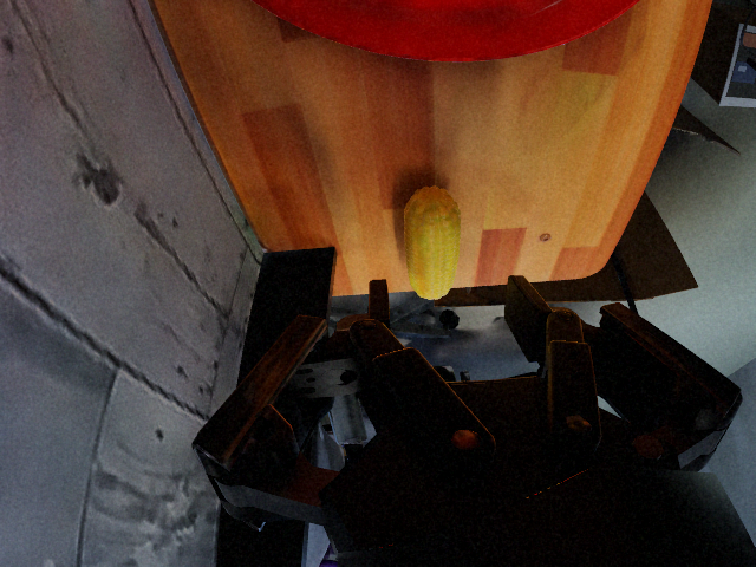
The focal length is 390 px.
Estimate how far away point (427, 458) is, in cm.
7.5
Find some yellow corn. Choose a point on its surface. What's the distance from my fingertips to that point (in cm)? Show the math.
Where the fingertips would meet: pixel (446, 294), depth ≈ 17.1 cm
Yellow corn: pixel (425, 220), depth ≈ 18.8 cm
Forward = object depth - fingertip depth = 18.8 - 17.1 = 1.7 cm
Right of the fingertips ≈ -0.7 cm
Down from the fingertips ≈ -3.6 cm
Total distance = √(forward² + right² + down²) = √(1.7² + (-0.7)² + (-3.6)²) = 4.0 cm
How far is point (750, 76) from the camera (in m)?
0.455
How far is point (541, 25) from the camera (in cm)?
11.7
